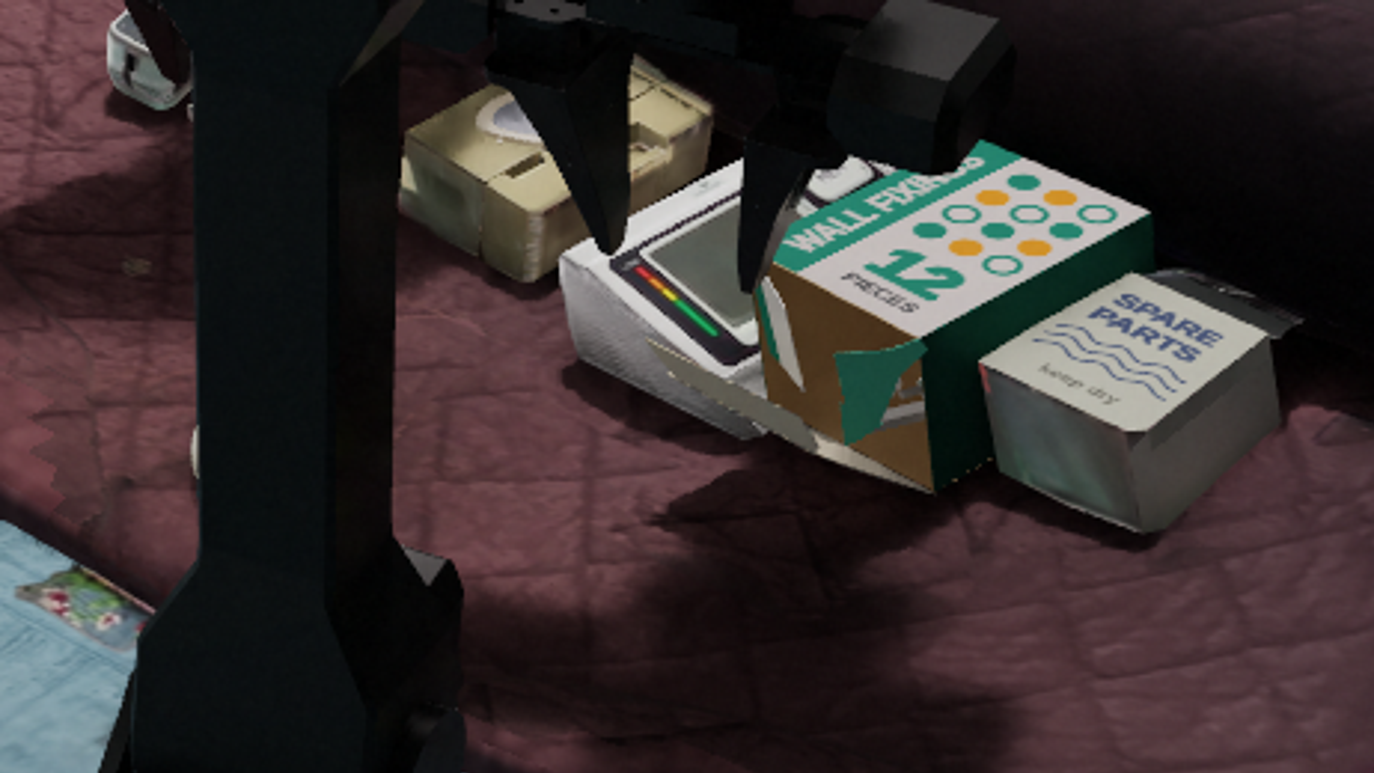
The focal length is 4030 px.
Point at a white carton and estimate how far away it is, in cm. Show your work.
Location: (1197, 390)
Endpoints: (1014, 339), (1260, 441)
Size in pixels = sqrt((1260 - 1014)^2 + (441 - 339)^2) = 266 px
Real size: about 9.3 cm
Depth = focal length * real size / size in pixels = 4030 * 9.3 / 266 = 140.9 cm
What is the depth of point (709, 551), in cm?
133.4
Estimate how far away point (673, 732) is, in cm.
125.4
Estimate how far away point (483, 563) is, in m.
1.326
